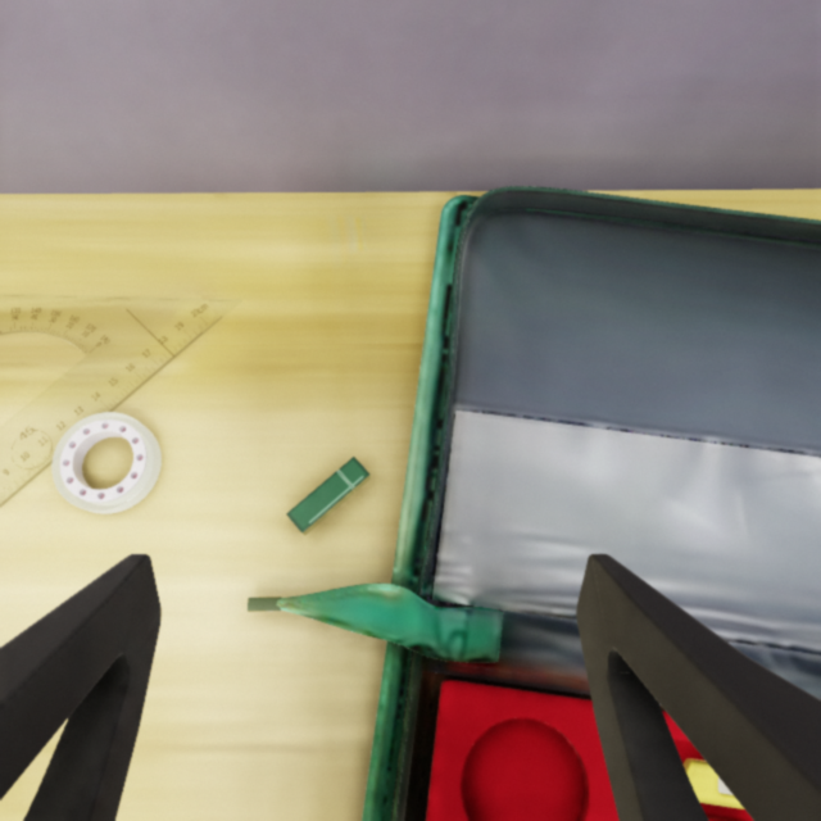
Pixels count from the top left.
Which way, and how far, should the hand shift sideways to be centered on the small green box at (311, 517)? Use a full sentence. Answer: The lateral move that lines the hand up with the small green box is 1.2 inches left.
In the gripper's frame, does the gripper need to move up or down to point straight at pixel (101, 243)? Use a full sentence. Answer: For pointing at pixel (101, 243), the required vertical shift in the end effector's frame is down.
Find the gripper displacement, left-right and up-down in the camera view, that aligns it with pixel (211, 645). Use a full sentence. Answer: Getting the TCP in line with pixel (211, 645) takes 2.8 inches left and 5.8 inches down.
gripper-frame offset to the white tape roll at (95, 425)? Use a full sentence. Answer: The TCP reaches the white tape roll at (95, 425) after a tool-frame translation of 4.9 inches left, 3.0 inches down and 7.0 inches forward.
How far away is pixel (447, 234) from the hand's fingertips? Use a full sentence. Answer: Distance from the claw tips to pixel (447, 234) is estimated at 8.4 inches.
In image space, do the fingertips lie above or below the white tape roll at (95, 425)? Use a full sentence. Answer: In the image, the fingertips are below the white tape roll at (95, 425).
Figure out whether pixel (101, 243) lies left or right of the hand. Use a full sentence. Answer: With respect to the fingers, pixel (101, 243) is located on the left.
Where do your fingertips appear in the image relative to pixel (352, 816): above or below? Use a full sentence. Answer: The fingertips appear above pixel (352, 816) in the image.
